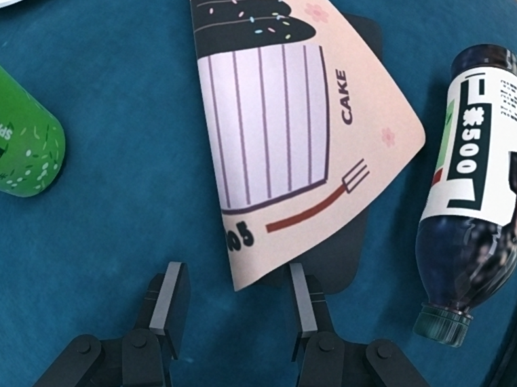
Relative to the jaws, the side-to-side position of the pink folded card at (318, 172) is 34 mm to the right.
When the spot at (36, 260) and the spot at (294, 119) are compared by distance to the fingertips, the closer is the spot at (294, 119).
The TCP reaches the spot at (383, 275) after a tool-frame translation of 86 mm to the right, 28 mm down and 27 mm forward.
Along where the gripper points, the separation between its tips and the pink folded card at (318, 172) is 20 mm.
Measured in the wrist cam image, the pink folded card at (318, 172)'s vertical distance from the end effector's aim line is 45 mm up.
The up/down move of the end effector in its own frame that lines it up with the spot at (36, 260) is 15 mm down.
